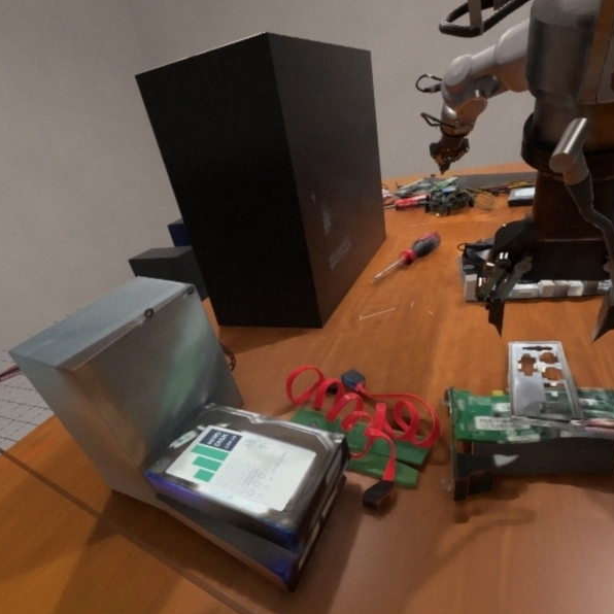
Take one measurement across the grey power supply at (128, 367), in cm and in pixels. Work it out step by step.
True span: about 16.4 cm
Edges: (75, 440), (190, 284)
Span in the image = sqrt((190 - 75)^2 + (440 - 284)^2) = 194 px
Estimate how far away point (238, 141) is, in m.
0.460
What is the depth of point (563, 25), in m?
0.160
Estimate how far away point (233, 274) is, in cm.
56.5
